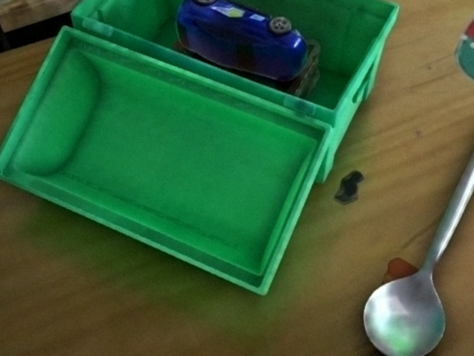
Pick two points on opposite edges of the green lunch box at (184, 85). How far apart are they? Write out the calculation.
Actual span ≈ 14.4 cm
Edges: (60, 30), (334, 152)
Span in pixels = √((334 − 60)² + (152 − 30)²) = 300 px
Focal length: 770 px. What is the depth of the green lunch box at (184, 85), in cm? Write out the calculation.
Distance = focal length × actual span ÷ span in pixels = 770 × 14.4 ÷ 300 = 37.0 cm
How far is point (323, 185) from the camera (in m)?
0.386
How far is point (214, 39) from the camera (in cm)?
37.2
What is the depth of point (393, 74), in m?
0.435
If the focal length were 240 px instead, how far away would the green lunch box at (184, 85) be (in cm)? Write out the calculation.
Distance = focal length × actual span ÷ span in pixels = 240 × 14.4 ÷ 300 = 11.5 cm
